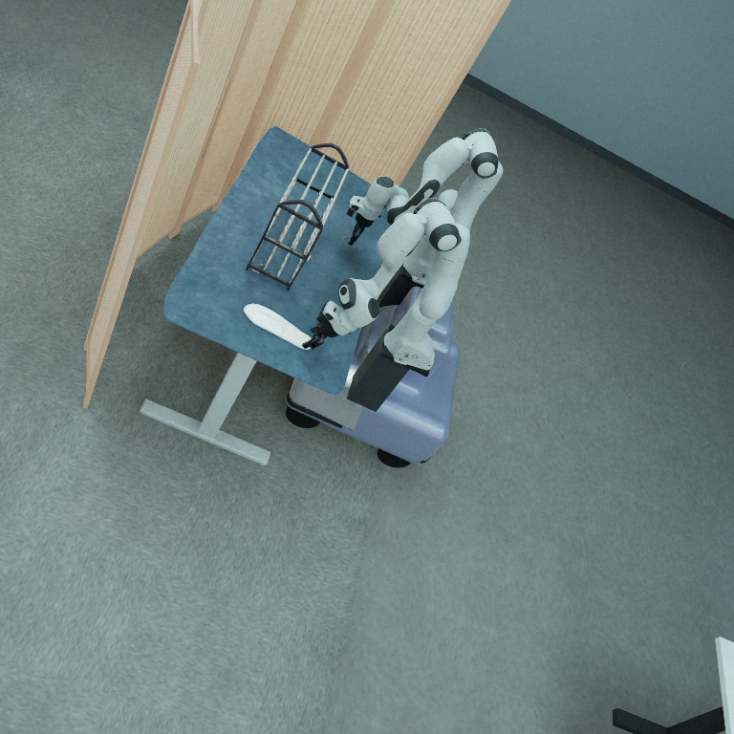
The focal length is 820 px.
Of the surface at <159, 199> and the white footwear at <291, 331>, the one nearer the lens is the white footwear at <291, 331>.
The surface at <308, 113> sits 4.06m from the camera.
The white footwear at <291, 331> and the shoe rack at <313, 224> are 0.42m apart.
